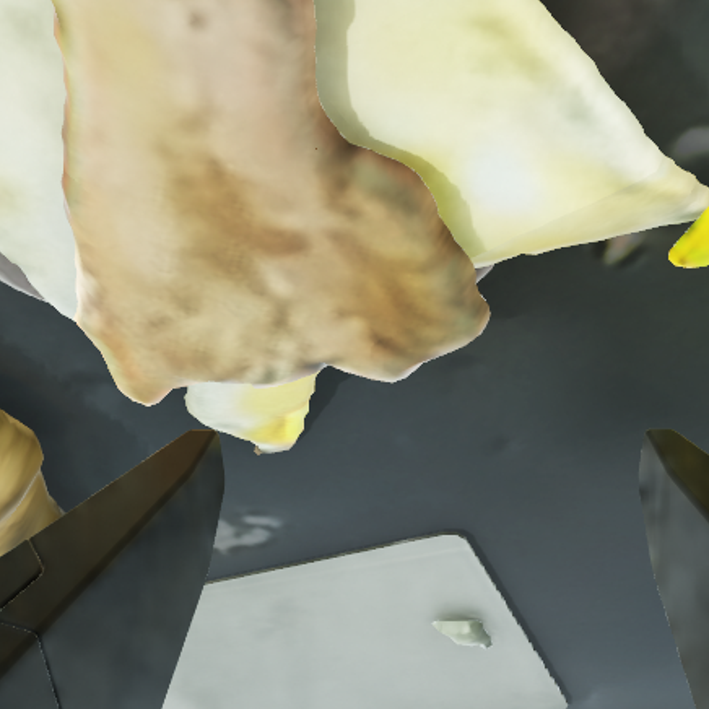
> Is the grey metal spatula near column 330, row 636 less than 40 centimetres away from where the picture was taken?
yes
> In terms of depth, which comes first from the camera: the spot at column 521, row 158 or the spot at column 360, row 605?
the spot at column 521, row 158
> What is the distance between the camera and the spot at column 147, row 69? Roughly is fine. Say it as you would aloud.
thirteen centimetres
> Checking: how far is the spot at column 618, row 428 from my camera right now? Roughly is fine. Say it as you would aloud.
twenty-three centimetres
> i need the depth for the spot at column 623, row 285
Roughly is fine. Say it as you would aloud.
nineteen centimetres
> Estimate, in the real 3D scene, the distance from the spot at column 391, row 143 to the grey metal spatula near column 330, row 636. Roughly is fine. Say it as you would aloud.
eighteen centimetres
